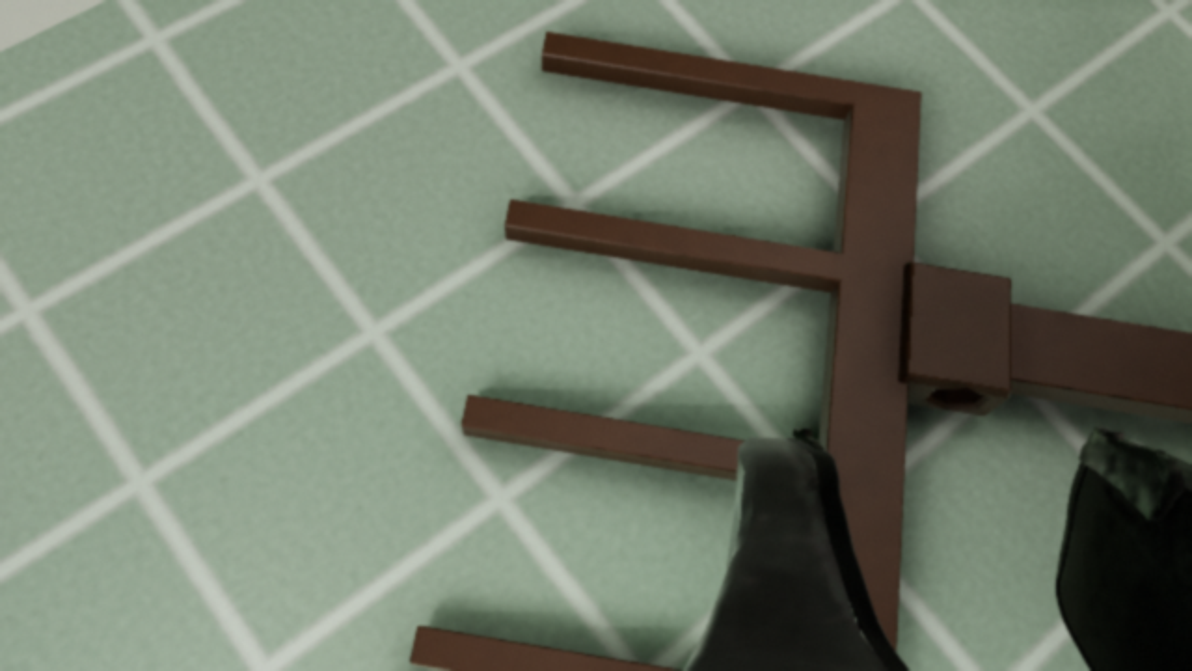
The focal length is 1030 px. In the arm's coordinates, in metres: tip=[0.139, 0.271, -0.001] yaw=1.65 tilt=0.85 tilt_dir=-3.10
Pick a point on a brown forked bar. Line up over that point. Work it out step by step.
Brown forked bar: pixel (906, 328)
Going straight down, the gripper lands at: (788, 569)
Gap right in the image ≈ 0.021 m
Gap up in the image ≈ 0.041 m
Image right, in the arm's axes = (cos(yaw), sin(yaw)) = (cos(1.65), sin(1.65)) = (-0.079, 0.997)
Image up, in the arm's axes = (-sin(yaw), cos(yaw)) = (-0.997, -0.079)
Move = gap right * image right + gap up * image up = 0.021 * (-0.079, 0.997) + 0.041 * (-0.997, -0.079) = (-0.043, 0.018) m
Goal = tip + move = (0.139, 0.271) + (-0.043, 0.018) = (0.096, 0.289) m
Distance to move = sqrt((-0.043)^2 + 0.018^2) = 0.047 m
Already lined up (within 0.02 m)? 0.047 >= 0.02, so no
